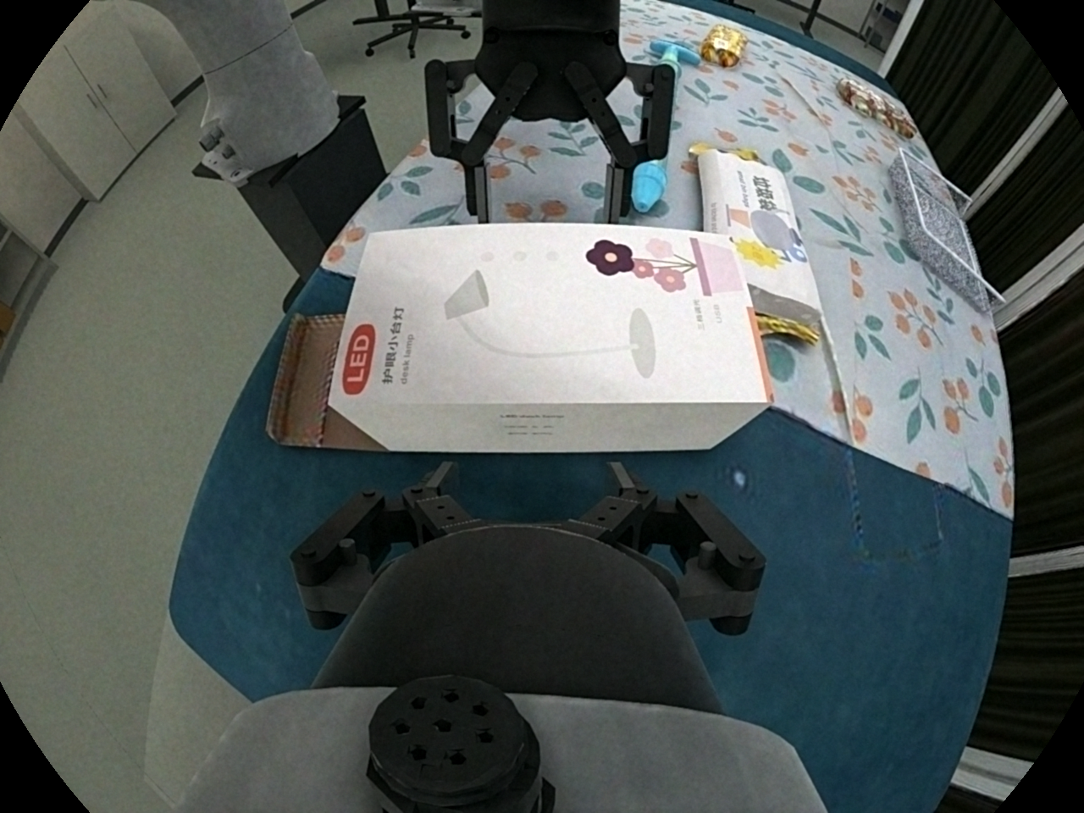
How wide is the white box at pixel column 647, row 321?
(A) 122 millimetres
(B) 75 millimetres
A
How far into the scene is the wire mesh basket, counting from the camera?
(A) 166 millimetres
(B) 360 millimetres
B
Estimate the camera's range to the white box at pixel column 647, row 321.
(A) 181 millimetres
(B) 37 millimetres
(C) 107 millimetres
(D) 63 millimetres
A
